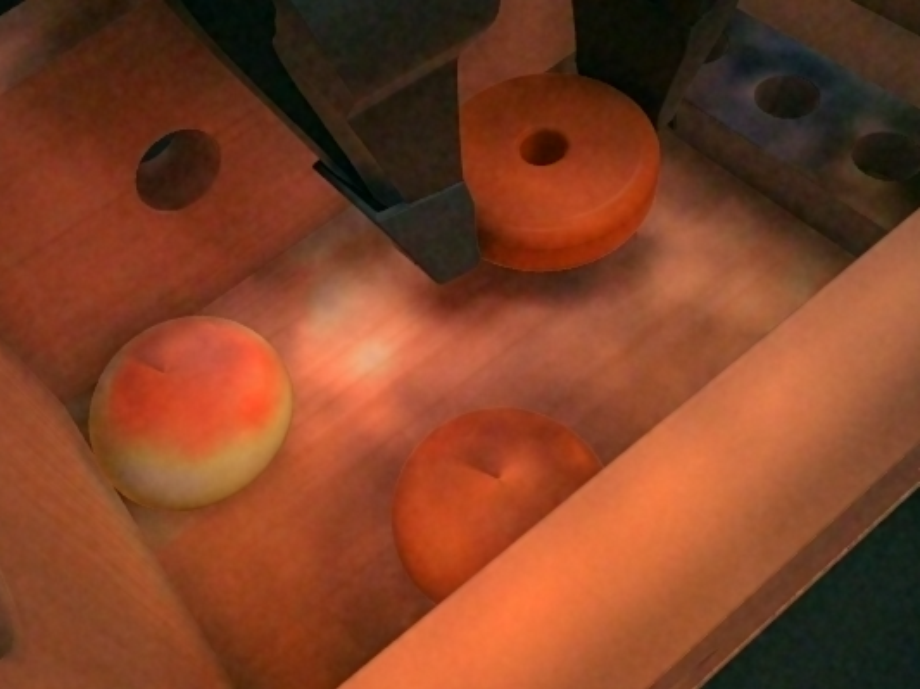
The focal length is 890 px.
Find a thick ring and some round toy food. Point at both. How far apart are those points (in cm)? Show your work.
Thick ring: at (535, 139), depth ≈ 14.7 cm
Round toy food: at (157, 404), depth ≈ 14.7 cm
Gap in the image plane ≈ 7.7 cm
Depth gap = 14.7 − 14.7 = 0.0 cm
Total distance = √(gap in the image plane² + depth gap²) = √(7.7² + 0.0²) = 7.7 cm
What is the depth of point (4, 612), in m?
0.063
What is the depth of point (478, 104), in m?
0.151
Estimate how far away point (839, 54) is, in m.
0.181
